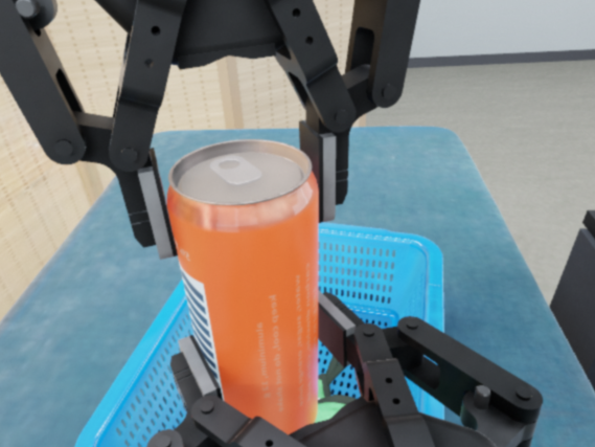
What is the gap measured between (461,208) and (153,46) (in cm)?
71.2

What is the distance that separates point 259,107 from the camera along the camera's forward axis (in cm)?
149.8

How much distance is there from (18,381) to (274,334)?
48.5cm

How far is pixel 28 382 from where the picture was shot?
1.681 ft

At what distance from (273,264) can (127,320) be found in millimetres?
494

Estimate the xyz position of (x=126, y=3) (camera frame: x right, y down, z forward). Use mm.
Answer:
(-48, -61, 124)

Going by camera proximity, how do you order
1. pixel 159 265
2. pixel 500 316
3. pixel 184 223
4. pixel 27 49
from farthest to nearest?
1. pixel 159 265
2. pixel 500 316
3. pixel 184 223
4. pixel 27 49

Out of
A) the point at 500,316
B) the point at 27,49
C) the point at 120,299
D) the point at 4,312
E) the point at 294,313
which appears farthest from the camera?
the point at 4,312

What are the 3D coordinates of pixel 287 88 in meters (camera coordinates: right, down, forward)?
(-0.037, -0.451, 1.520)

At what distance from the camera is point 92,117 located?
0.147 meters

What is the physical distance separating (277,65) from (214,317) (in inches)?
55.06

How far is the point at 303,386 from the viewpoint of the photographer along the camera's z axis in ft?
0.671

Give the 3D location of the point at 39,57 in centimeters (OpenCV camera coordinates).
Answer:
(-7.2, -4.6, 12.2)

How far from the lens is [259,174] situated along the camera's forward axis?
0.166 metres

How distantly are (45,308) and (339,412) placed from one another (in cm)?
58.0

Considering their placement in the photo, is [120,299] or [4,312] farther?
[4,312]

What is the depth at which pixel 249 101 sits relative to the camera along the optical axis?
1.466 m

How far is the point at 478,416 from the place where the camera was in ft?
0.542

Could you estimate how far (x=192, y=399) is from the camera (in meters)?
0.175

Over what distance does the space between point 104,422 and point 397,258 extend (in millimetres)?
352

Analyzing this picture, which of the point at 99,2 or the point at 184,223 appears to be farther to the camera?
the point at 184,223

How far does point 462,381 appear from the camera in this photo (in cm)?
17.6

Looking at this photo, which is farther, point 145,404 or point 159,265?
point 159,265
